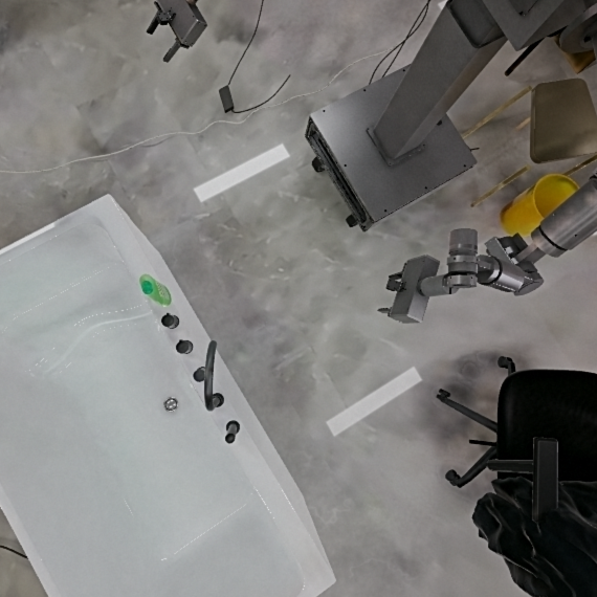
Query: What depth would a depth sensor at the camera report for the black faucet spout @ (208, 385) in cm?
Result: 105.4 centimeters or so.
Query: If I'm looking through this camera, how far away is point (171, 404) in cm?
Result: Depth: 172.4 centimeters.
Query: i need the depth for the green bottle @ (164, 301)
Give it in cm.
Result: I'd estimate 125.1 centimeters.
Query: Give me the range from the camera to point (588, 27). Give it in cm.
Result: About 74.8 centimeters.
